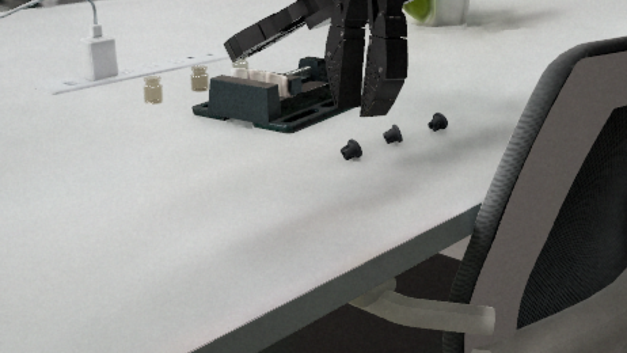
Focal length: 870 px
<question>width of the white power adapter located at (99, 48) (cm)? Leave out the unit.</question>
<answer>4.3</answer>
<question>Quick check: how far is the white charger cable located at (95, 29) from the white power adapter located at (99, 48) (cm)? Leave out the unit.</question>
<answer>2.4</answer>
